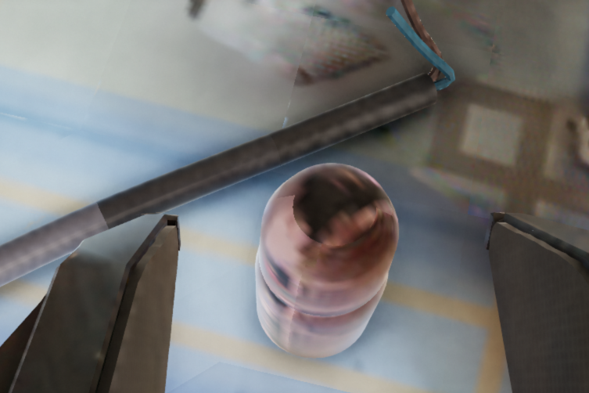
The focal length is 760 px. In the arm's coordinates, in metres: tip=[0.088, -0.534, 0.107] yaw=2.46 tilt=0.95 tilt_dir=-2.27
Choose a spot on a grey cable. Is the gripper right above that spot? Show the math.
Grey cable: pixel (148, 198)
Going straight down, the gripper lands at: (324, 293)
Error right in the image ≈ -0.033 m
Error up in the image ≈ 0.016 m
Image right, in the arm's axes = (cos(yaw), sin(yaw)) = (cos(2.46), sin(2.46)) = (-0.777, 0.630)
Image up, in the arm's axes = (-sin(yaw), cos(yaw)) = (-0.630, -0.777)
Move = error right × image right + error up × image up = -0.033 × (-0.777, 0.630) + 0.016 × (-0.630, -0.777) = (0.016, -0.033) m
Target = tip + move = (0.088, -0.534) + (0.016, -0.033) = (0.104, -0.567) m
Distance to move = √(0.016² + (-0.033)²) = 0.037 m
Lined up (within 0.02 m)? 0.037 ≥ 0.02, so no
